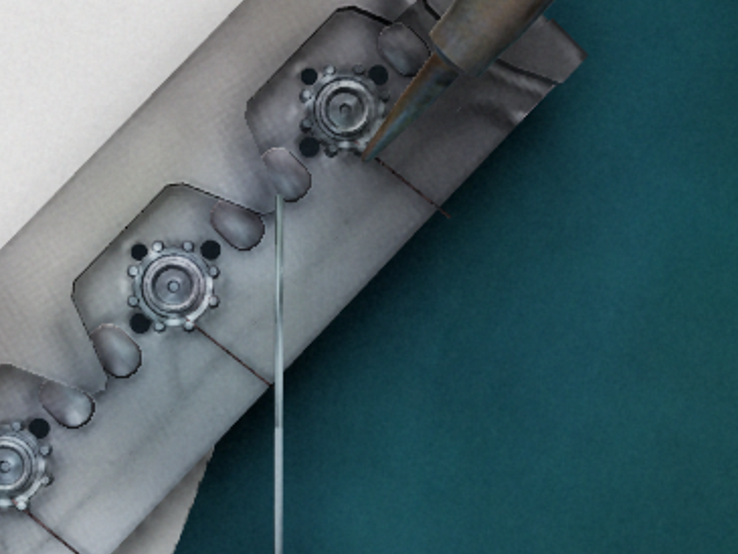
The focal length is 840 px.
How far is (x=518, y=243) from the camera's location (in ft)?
0.406

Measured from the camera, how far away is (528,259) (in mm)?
124

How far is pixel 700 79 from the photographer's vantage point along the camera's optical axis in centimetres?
13.1

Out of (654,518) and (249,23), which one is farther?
(654,518)

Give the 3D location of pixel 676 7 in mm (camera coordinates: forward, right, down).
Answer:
(131, 43, -38)

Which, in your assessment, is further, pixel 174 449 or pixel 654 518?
pixel 654 518

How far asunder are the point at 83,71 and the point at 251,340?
0.044 m

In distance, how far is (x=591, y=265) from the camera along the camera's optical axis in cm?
12.6

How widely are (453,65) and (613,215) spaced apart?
0.042 metres

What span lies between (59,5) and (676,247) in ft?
0.303

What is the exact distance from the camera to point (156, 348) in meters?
0.100

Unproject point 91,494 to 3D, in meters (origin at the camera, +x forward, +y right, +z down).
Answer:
(0.097, -0.033, 0.026)

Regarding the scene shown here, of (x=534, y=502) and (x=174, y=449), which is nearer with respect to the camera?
(x=174, y=449)

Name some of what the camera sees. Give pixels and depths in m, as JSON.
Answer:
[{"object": "thin silver solder wire", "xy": [278, 290], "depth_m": 0.093}]

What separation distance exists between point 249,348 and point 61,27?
0.051 meters

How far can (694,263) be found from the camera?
12.9 cm

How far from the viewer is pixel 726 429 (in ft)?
0.422

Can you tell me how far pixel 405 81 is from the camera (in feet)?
0.357
